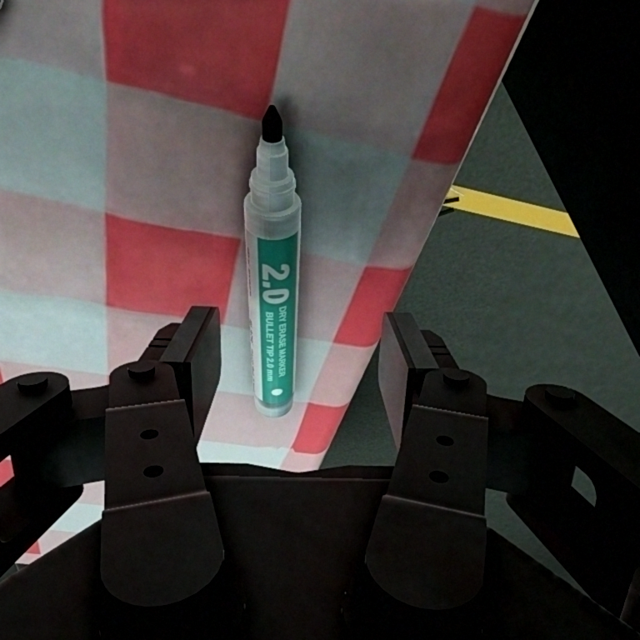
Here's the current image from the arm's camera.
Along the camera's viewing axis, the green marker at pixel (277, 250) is 16.4 cm out.
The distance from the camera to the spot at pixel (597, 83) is 35.3 cm.
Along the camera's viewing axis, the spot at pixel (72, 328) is 21.0 cm out.
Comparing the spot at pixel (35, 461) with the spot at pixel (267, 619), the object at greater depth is the spot at pixel (35, 461).
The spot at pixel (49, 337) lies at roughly 21.3 cm from the camera.
